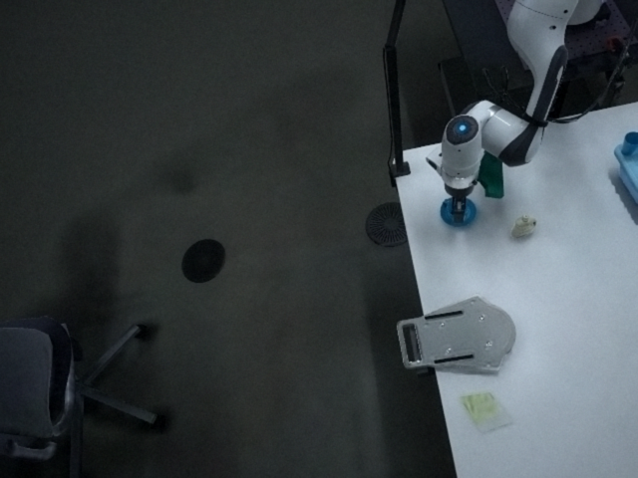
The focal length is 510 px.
Q1. Which sits further from the lens, the yellow sticky note at (479, 409) or point (414, 420)?
A1. point (414, 420)

Q2. How much extra depth does the chair at (46, 381) have over the grey plate at (478, 331) (meters)?
A2. 0.44 meters

Q3. i need the depth for point (230, 329)
(in meters)
A3. 2.13 meters

Q4. As seen in the photo, which lies farther from the camera: point (526, 221) or point (303, 82)?
A4. point (303, 82)

Q5. How far does point (427, 47) lie from the point of view of this shot (meters)?
A5. 2.60 meters

Q6. Give an estimate of the distance between the chair at (46, 381) and the grey plate at (478, 331). (in meters)
A6. 1.39 meters

Q7. Estimate the distance from the camera to point (255, 245). (in meters)
A7. 2.29 meters

Q8. Depth reading at point (215, 196) (meters)?
A8. 2.46 meters

